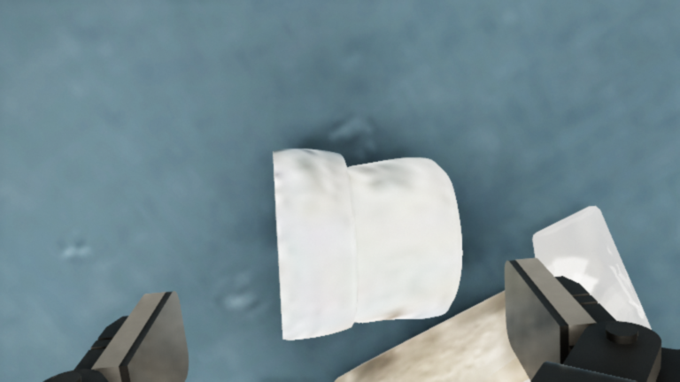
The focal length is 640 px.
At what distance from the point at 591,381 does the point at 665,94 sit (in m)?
0.150

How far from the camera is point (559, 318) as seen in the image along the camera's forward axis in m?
0.116

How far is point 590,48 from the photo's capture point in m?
0.202

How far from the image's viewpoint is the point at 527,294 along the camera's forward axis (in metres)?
0.133

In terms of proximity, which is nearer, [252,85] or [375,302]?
[375,302]

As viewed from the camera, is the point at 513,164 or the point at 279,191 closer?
the point at 279,191

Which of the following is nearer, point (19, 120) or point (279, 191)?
point (279, 191)

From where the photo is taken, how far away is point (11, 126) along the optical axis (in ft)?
0.685

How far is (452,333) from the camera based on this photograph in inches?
8.36

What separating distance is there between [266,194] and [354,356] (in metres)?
0.067

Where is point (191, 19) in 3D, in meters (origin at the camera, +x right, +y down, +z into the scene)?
(-0.047, -0.054, 0.200)

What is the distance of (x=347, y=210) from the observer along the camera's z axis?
0.165m

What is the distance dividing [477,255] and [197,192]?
9.8 cm

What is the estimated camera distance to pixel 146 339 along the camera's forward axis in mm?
126

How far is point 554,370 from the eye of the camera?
89 millimetres

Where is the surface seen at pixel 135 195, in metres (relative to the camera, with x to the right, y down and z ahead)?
(-0.069, 0.002, 0.214)

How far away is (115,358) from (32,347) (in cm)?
13.3
